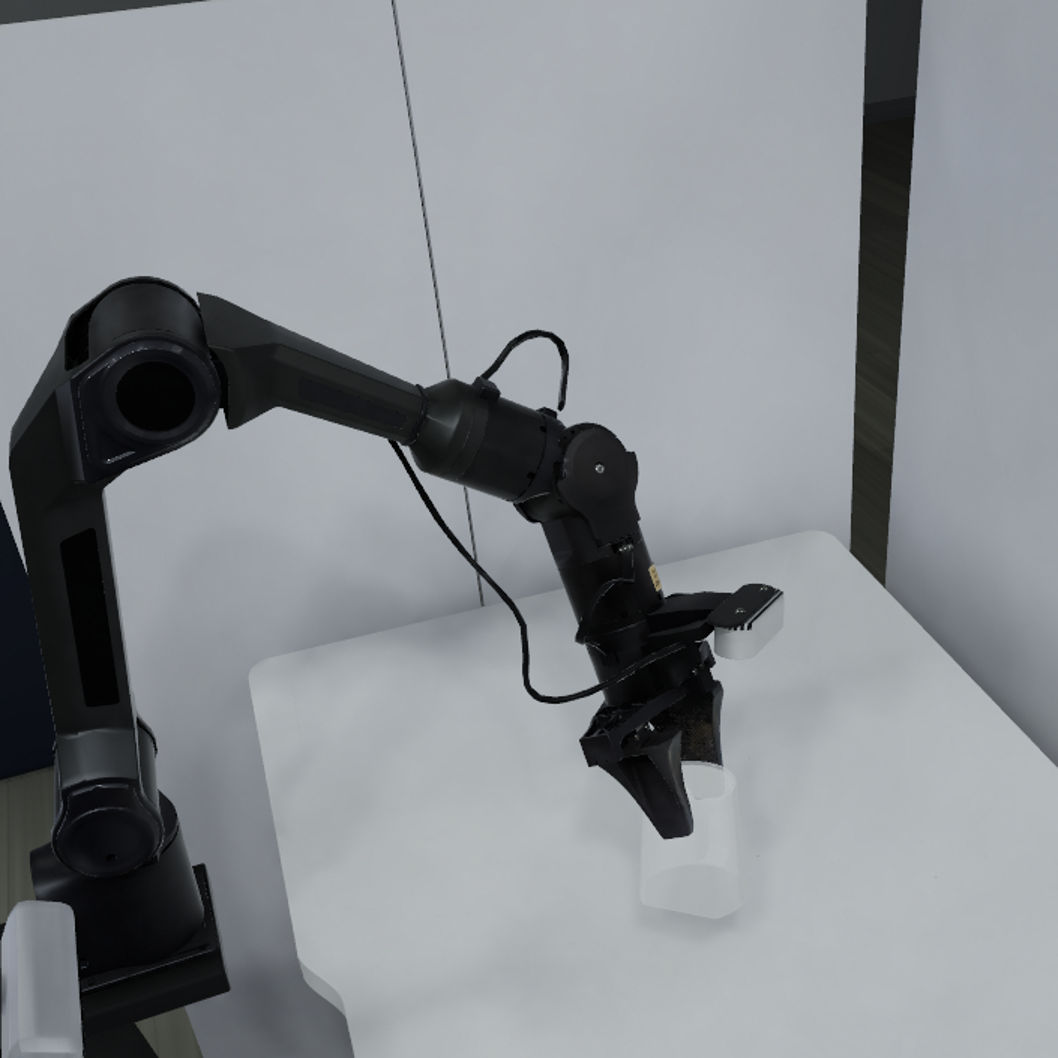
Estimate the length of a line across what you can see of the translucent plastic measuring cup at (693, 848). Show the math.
Real span ≈ 9.7 cm
Edges: (693, 760), (693, 913)
Span in the image = 913 - 760 = 153 px
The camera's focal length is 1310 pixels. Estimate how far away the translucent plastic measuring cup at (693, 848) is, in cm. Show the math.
Depth = focal length · real span / span in the image = 1310 · 9.7 / 153 = 83.1 cm
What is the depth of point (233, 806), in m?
1.312
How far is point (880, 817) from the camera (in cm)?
101.5
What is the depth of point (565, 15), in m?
1.042
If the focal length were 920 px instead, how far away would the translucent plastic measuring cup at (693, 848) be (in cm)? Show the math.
Depth = focal length · real span / span in the image = 920 · 9.7 / 153 = 58.3 cm
